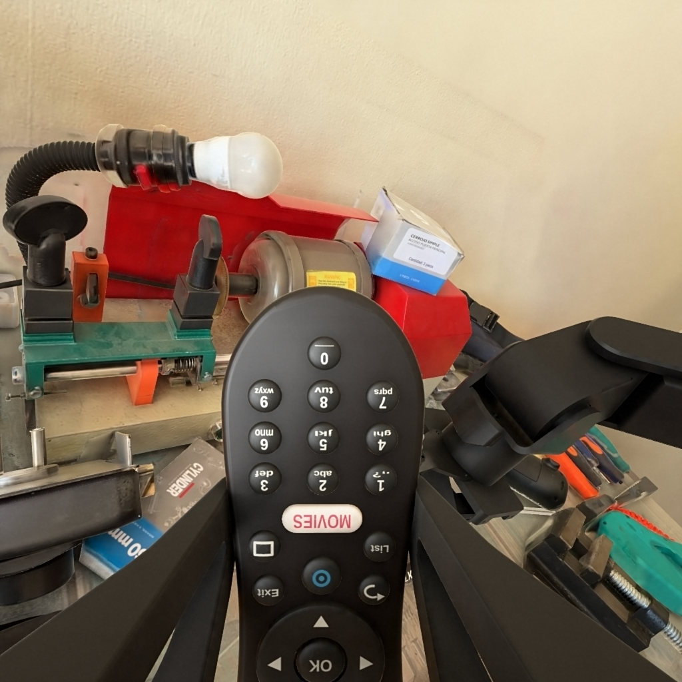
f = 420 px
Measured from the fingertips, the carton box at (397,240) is 14.7 inches away.
